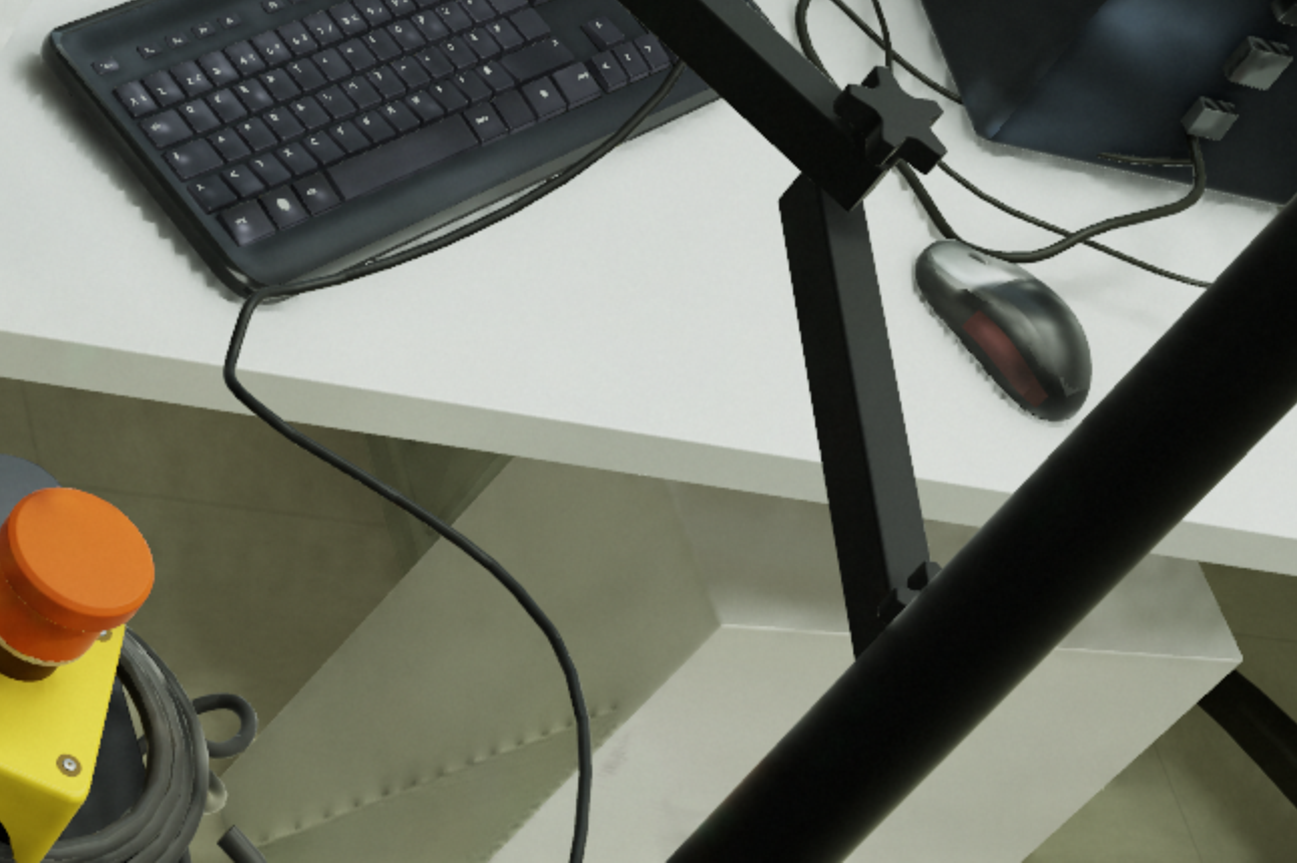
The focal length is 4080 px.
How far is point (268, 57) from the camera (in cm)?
189.9
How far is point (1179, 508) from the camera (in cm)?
94.4
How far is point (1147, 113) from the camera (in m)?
2.24
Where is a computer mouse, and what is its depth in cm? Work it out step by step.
Pixel: (1020, 334)
Opposite edges: (942, 238), (1083, 405)
Apparent size = sqrt((1083 - 942)**2 + (405 - 238)**2) = 219 px
True size ~ 11.6 cm
Distance from the camera = focal length * true size / apparent size = 4080 * 11.6 / 219 = 216.1 cm
